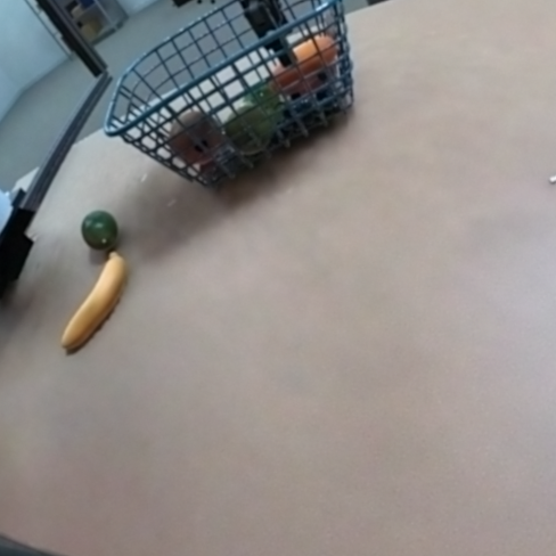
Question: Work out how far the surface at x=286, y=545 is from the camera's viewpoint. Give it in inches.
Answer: 13.4 in

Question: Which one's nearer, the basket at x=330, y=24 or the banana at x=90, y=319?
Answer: the basket

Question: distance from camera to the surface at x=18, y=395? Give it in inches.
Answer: 25.5 in

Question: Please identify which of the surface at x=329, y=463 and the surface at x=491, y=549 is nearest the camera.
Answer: the surface at x=491, y=549

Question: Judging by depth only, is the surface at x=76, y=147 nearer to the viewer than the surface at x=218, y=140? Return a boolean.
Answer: false

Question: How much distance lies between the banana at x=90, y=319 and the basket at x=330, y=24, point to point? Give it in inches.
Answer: 18.9 in

